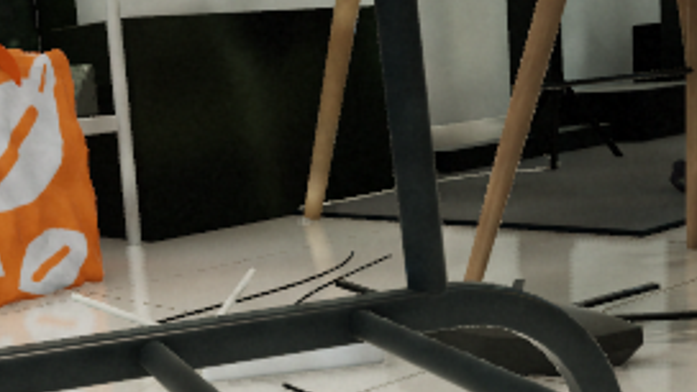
Pick the nearer of the spot at (288, 370) and the clothes rack at (388, 329). Answer in JSON. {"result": "clothes rack at (388, 329)"}
Which of the spot at (219, 175) and the spot at (657, 167) is at the front, depth-wise? Answer in JSON. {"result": "spot at (219, 175)"}
Let me know the depth of the spot at (165, 75). Answer in m. Answer in JSON. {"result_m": 1.85}
Is the spot at (70, 11) nearer than 0.99 meters to the camera or not? Answer in JSON. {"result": false}
How far is the spot at (541, 183) from me, looking through this camera in m? Answer in JSON. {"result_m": 2.18}
At what distance from the camera does the spot at (308, 106) appear in m? Answer in JSON. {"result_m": 2.07}
Tell me how far it is between the spot at (657, 167) and the clothes rack at (388, 329). Answer in m. Answer in JSON. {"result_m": 1.83}
how far the spot at (288, 370) from the spot at (541, 183)
Answer in m. Answer in JSON. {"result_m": 1.28}
